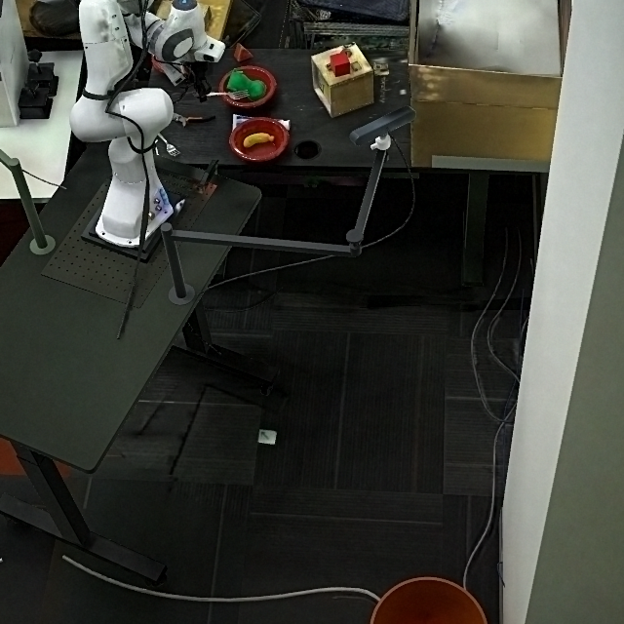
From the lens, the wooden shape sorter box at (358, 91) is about 3.91 m away.
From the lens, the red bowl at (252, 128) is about 3.91 m away.
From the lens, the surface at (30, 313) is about 3.34 m away.
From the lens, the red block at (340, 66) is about 3.83 m away.
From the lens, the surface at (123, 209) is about 3.37 m away.
